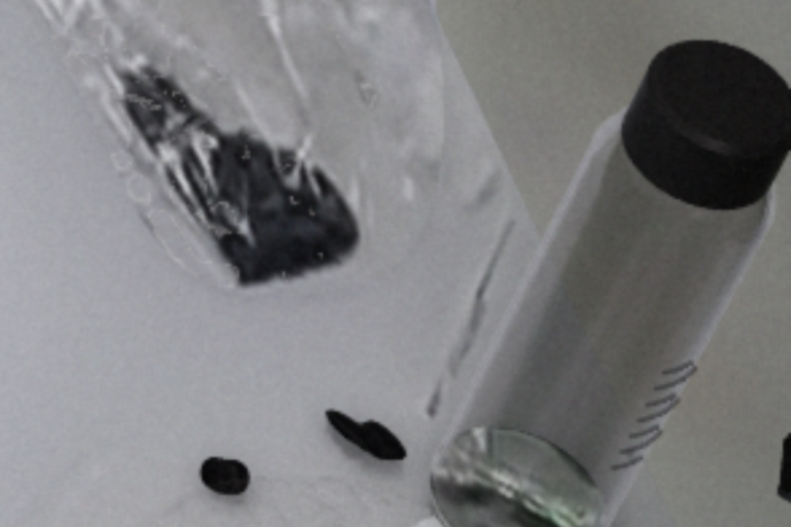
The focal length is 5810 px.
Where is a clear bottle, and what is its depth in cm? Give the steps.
Pixel: (560, 353)
Edges: (508, 306), (680, 394)
Size in the image = sqrt((680 - 508)^2 + (394 - 306)^2) = 193 px
Real size ≈ 7.1 cm
Depth = focal length * real size / size in the image = 5810 * 7.1 / 193 = 213.7 cm
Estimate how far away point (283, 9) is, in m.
2.37
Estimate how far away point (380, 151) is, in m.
2.33
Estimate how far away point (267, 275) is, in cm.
227.0
